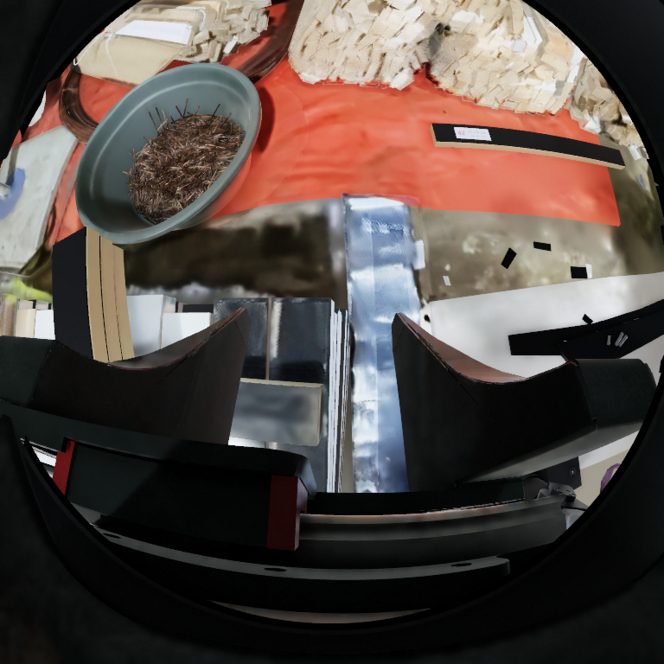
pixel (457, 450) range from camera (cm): 7.7
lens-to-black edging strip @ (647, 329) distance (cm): 41.1
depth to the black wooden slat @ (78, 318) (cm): 18.0
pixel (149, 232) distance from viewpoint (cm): 36.1
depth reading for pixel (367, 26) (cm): 35.1
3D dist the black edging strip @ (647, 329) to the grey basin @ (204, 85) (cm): 86.0
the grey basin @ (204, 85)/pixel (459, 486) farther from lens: grey basin @ (204, 85)
